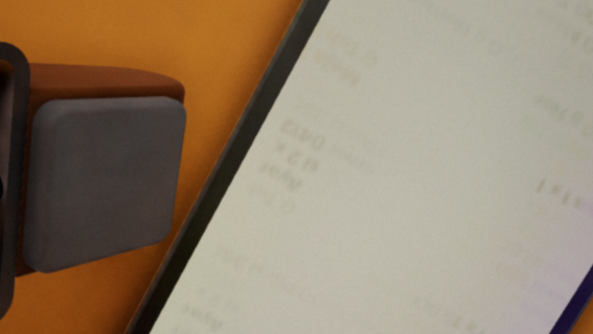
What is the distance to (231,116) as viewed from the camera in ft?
0.446

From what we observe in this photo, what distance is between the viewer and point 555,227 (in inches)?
5.21

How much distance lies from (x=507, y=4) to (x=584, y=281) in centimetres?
5.8

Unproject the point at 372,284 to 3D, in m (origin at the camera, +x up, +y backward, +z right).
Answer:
(-0.023, -0.132, 0.015)

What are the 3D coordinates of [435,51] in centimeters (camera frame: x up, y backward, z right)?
(2.2, -12.5, 2.6)

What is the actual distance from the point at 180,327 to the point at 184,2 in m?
0.064

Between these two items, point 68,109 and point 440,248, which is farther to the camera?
point 440,248

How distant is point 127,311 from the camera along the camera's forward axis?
0.466 ft

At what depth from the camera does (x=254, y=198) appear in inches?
5.05

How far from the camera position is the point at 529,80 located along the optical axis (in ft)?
0.417

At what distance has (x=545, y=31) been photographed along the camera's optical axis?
12.6 cm

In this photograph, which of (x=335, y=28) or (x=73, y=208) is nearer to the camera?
(x=73, y=208)

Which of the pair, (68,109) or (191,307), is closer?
(68,109)

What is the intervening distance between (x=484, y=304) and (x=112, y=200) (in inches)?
3.17

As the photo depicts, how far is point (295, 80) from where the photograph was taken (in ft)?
0.409

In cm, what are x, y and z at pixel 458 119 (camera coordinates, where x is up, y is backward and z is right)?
(0.9, -12.8, 3.1)

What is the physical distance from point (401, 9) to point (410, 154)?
0.027m

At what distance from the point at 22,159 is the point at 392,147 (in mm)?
70

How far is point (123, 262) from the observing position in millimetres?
140

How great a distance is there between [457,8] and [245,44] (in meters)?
0.042

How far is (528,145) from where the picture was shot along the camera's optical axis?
129 mm
